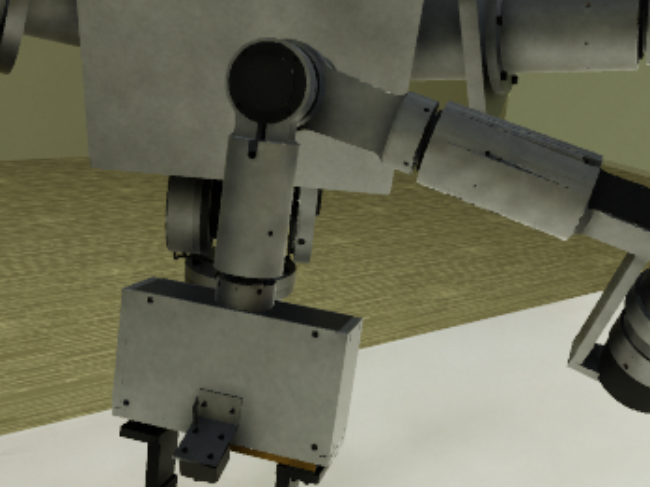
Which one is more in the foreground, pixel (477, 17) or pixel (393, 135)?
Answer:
Pixel (393, 135)
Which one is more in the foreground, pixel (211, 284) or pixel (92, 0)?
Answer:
Pixel (92, 0)
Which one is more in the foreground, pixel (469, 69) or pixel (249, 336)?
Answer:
Pixel (249, 336)
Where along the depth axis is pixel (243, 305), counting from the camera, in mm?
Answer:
498mm
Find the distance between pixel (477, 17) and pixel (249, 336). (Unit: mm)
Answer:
367mm
